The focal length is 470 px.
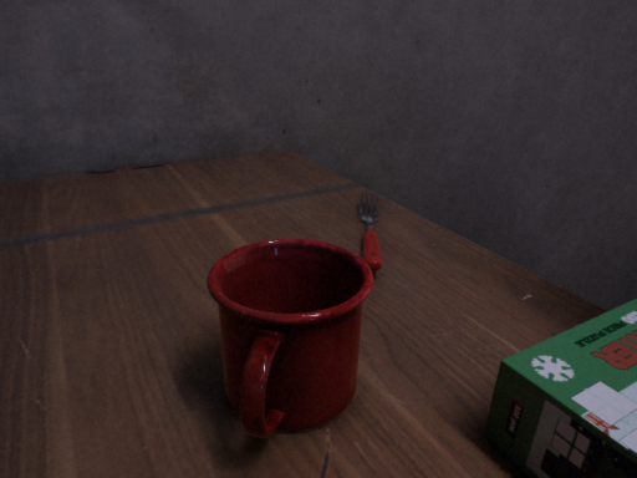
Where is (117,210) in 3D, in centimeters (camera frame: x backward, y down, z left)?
(-56.2, -3.3, 23.8)

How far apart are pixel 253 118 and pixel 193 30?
6.27 inches

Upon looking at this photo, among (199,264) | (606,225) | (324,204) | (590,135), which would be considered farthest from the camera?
(606,225)

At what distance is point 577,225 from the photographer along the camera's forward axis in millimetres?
1356

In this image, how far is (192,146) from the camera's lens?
0.756m

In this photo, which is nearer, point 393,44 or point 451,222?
point 393,44

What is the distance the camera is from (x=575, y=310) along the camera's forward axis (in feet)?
1.258

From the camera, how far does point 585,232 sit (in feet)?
4.546

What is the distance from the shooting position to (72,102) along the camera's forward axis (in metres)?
0.656

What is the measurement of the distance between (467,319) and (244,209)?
0.306 m

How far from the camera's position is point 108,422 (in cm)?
26.7

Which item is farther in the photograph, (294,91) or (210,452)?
(294,91)

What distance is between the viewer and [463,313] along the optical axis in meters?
0.377

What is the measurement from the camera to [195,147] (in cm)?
75.9

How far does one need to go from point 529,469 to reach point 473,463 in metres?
0.027

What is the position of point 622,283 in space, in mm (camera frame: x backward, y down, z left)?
(-1609, 150, -1033)

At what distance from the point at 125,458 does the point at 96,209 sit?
38.8cm

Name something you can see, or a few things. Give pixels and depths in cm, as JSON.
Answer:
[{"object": "red cup", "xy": [288, 331], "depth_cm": 23.3}, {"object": "fork", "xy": [370, 245], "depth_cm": 45.1}]
